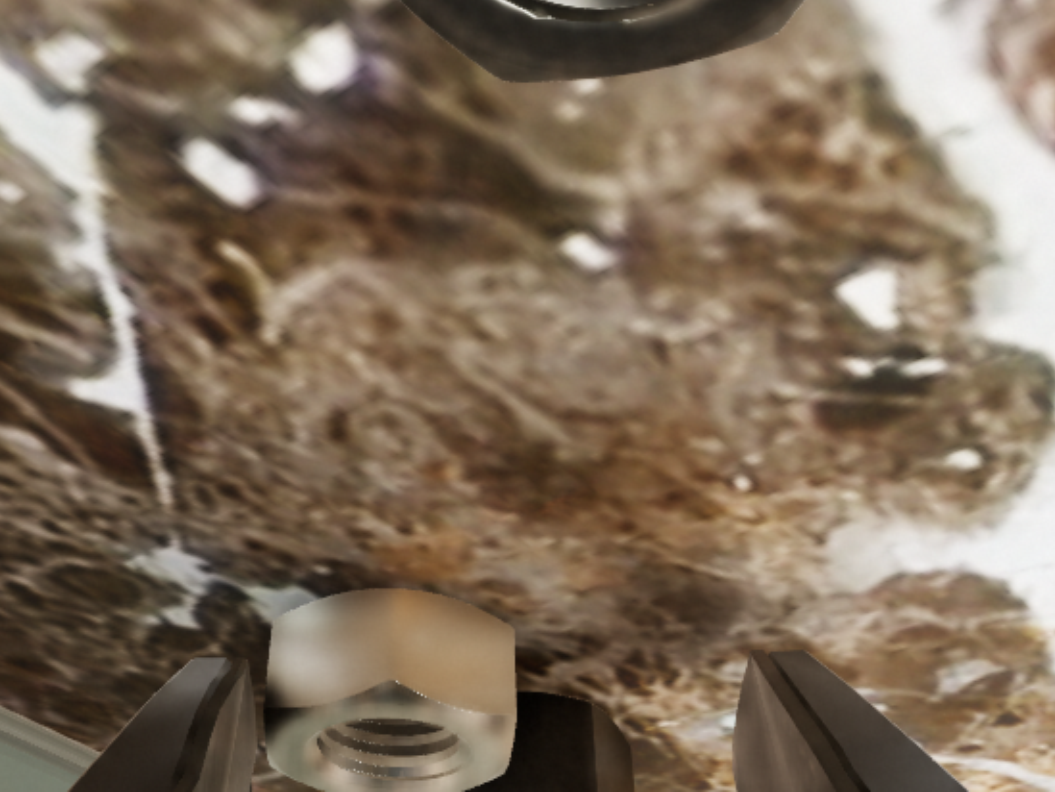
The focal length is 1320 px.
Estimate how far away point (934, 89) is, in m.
0.072
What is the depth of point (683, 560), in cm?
10.9
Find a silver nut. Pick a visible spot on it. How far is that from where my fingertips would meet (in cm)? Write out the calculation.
Where the fingertips would meet: pixel (498, 728), depth ≈ 11.1 cm
Silver nut: pixel (373, 731), depth ≈ 12.3 cm
Ahead = object depth - fingertip depth = 12.3 - 11.1 = 1.2 cm
Right of the fingertips ≈ -1.1 cm
Down from the fingertips ≈ 0.4 cm
Distance = sqrt(ahead^2 + right^2 + down^2) = sqrt(1.2^2 + (-1.1)^2 + 0.4^2) = 1.7 cm
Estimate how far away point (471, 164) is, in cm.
7.7
